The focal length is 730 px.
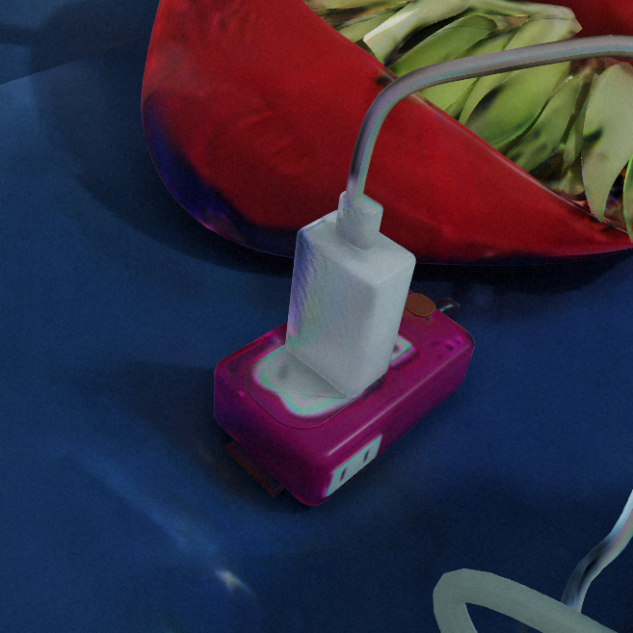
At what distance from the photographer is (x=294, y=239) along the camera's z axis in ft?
1.146

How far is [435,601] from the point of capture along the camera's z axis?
0.128 metres

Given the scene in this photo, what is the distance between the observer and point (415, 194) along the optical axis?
1.128 ft

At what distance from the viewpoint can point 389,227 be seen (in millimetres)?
350

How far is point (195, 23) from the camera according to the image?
367 millimetres

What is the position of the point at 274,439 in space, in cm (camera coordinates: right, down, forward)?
(-1.5, 4.4, 25.8)

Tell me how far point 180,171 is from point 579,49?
214 millimetres

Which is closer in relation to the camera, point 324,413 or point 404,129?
point 324,413

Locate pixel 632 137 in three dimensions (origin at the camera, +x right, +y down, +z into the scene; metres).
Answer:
(0.175, -0.099, 0.400)

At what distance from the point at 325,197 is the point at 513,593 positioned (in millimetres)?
246

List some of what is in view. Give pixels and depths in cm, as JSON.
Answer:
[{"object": "magenta power strip", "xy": [329, 435], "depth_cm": 25.4}, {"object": "white plug adapter", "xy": [371, 289], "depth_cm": 22.9}, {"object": "palm leaf", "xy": [611, 117], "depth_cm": 41.2}, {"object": "charging cable", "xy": [527, 610], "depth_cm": 11.9}]

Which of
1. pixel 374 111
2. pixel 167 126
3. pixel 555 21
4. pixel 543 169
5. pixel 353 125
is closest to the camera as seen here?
pixel 374 111

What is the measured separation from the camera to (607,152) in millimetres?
378

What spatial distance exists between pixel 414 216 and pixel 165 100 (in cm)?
13.8

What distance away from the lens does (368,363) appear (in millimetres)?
257

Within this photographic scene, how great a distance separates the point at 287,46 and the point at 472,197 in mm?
111

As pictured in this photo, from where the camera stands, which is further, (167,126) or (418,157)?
(167,126)

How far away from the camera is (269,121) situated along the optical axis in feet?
1.109
